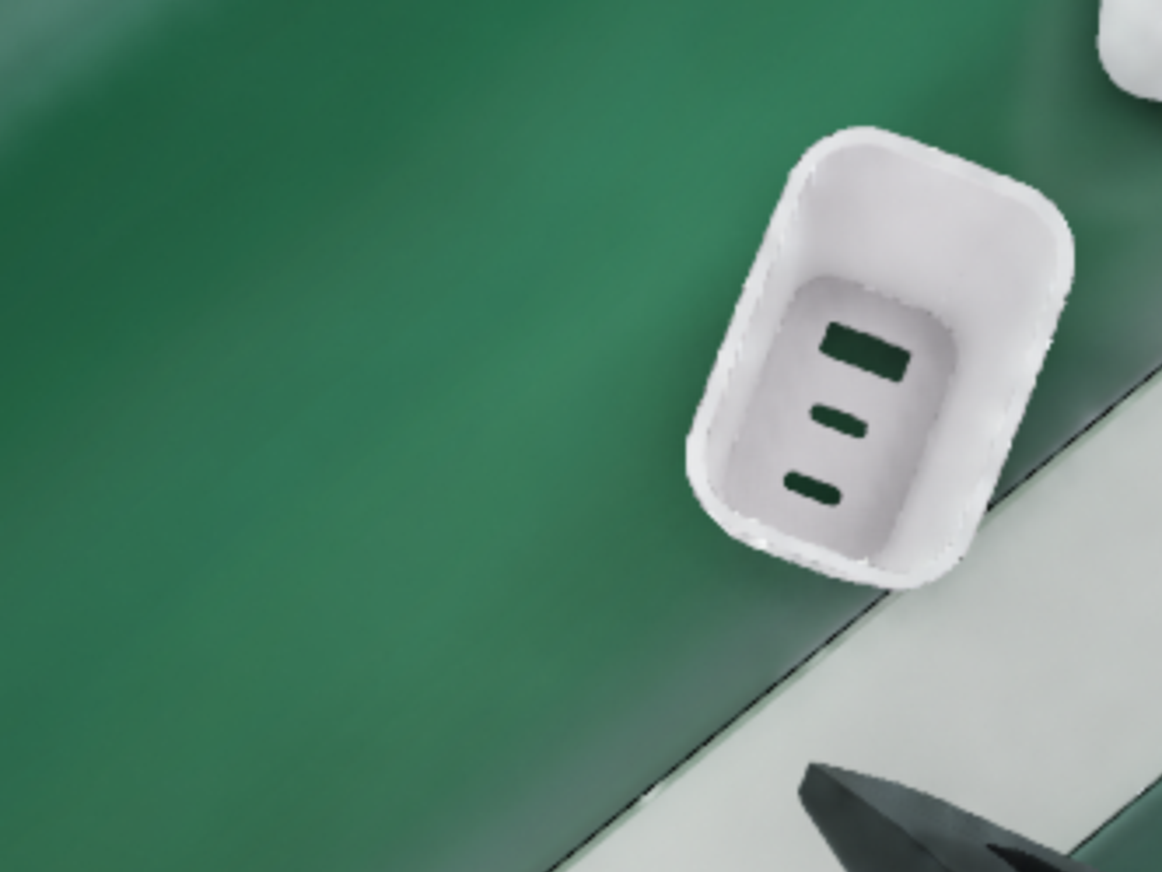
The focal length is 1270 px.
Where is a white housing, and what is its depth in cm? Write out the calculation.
Position in the image: (908, 204)
Endpoints: (801, 563), (957, 158)
Size in pixels = √((957 - 801)² + (563 - 158)²) = 434 px
True size ≈ 4.3 cm
Distance = focal length × true size / size in pixels = 1270 × 4.3 / 434 = 12.6 cm
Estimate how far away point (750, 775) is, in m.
0.172
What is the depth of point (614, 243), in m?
0.179
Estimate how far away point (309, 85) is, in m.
0.179
